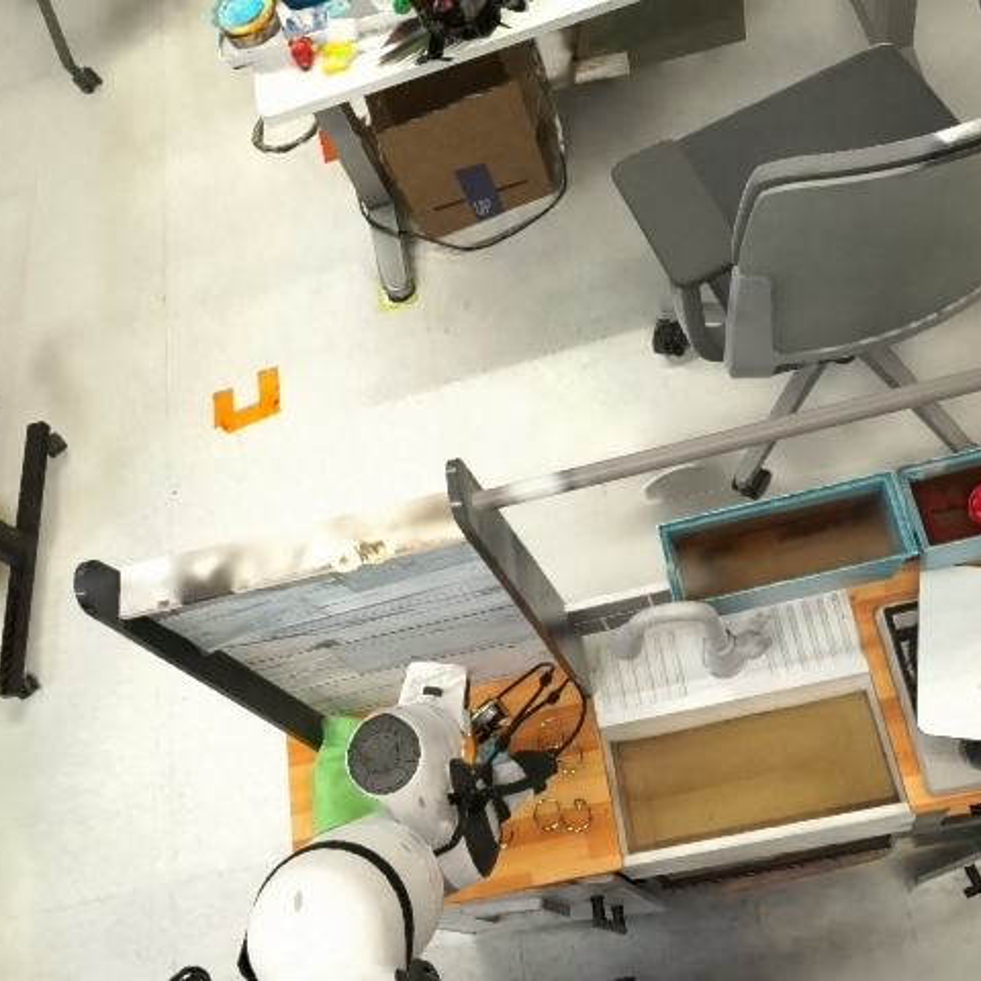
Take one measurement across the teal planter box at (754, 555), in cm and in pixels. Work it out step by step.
Actual span ≈ 26.1 cm
Edges: (668, 576), (907, 520)
Span in the image = √((907 - 668)² + (576 - 520)²) = 245 px
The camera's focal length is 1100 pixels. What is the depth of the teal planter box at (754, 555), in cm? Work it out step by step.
Distance from the camera = focal length × actual span / span in the image = 1100 × 26.1 / 245 = 117.2 cm
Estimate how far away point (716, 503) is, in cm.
202.5
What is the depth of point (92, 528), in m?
2.316
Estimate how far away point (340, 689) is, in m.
1.314
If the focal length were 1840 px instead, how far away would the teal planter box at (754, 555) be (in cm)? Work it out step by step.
Distance from the camera = focal length × actual span / span in the image = 1840 × 26.1 / 245 = 196.0 cm
